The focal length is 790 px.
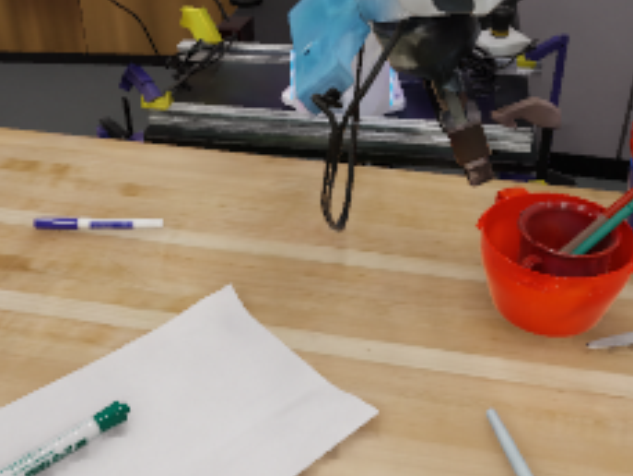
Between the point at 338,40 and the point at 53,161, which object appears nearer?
the point at 338,40

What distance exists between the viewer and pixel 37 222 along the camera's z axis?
851 millimetres

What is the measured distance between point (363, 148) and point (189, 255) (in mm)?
390

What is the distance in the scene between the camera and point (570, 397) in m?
0.647

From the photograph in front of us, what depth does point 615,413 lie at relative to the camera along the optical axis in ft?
2.072

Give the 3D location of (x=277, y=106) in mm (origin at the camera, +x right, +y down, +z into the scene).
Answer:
(-58, -203, 1205)

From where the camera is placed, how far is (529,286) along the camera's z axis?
0.660 m

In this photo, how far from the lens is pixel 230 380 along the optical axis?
26.37 inches

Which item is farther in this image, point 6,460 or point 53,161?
point 53,161

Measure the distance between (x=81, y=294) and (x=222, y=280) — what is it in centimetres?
13.3

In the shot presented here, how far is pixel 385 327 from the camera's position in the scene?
72.1cm

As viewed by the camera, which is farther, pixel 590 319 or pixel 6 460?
pixel 590 319

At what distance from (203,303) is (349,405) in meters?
0.179

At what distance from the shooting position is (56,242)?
841 mm

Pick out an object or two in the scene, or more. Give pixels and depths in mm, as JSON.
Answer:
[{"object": "large bright red cup", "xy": [548, 303], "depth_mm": 662}, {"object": "white marker", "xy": [34, 463], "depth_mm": 586}]

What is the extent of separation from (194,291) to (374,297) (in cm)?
17.2

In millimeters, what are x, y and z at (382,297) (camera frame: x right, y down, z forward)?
(64, 56, 757)

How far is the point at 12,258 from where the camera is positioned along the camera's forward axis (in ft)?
2.685
